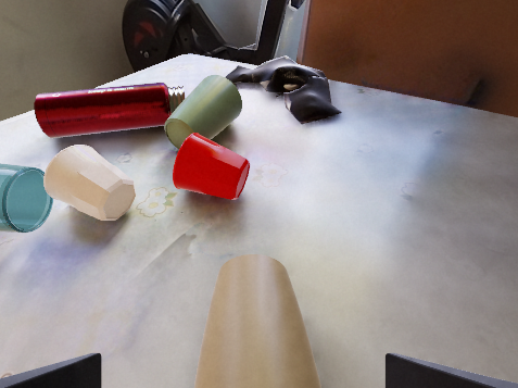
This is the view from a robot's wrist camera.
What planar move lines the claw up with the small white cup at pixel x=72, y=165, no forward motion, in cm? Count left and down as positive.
[15.6, -7.9]
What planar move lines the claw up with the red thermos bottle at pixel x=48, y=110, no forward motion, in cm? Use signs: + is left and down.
[24.8, -16.1]
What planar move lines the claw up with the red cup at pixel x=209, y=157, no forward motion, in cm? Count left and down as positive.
[2.7, -8.9]
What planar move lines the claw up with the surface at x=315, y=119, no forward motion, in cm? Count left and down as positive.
[-12.3, -16.2]
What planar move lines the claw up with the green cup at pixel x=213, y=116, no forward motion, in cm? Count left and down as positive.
[2.8, -14.9]
